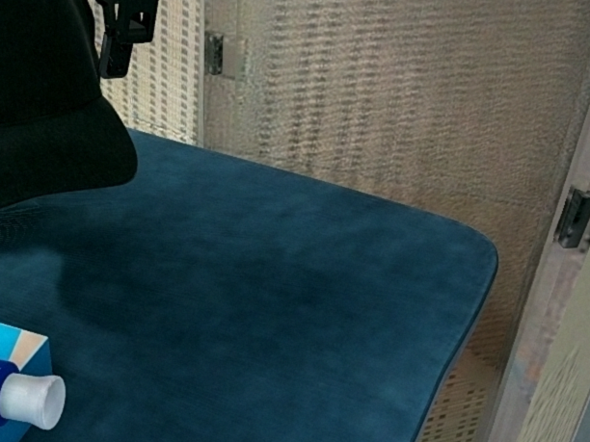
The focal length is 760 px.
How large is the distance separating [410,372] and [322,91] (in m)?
0.413

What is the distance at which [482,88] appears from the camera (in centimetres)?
95.6

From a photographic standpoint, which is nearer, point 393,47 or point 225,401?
point 225,401

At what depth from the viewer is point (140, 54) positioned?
36.52 inches

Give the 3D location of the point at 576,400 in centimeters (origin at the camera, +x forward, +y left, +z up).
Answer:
(108.2, -38.3, -24.7)

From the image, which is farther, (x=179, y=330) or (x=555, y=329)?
(x=555, y=329)

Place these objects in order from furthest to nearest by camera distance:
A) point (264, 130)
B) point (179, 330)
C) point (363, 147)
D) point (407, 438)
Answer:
point (363, 147)
point (264, 130)
point (179, 330)
point (407, 438)

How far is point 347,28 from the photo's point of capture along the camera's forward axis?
0.850m

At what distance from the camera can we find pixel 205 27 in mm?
789

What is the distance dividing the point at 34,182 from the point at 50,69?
0.098 meters

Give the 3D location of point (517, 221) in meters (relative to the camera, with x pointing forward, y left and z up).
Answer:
(1.095, -0.306, -0.002)

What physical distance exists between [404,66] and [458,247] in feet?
0.926

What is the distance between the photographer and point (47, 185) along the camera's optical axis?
0.459 metres

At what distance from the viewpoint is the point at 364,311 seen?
61.3 centimetres

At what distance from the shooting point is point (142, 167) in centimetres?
78.0

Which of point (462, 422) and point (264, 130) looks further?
point (462, 422)

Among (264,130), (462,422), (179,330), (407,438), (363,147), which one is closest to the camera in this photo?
(407,438)

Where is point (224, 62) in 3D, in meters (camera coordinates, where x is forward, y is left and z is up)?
(0.814, 0.076, 0.170)

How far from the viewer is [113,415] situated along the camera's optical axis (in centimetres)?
49.2

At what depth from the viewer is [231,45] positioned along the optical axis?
0.808 m

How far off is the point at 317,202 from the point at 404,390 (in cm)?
25.5

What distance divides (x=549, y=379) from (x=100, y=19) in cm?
68.9

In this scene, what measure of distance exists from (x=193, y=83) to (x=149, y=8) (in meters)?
0.336
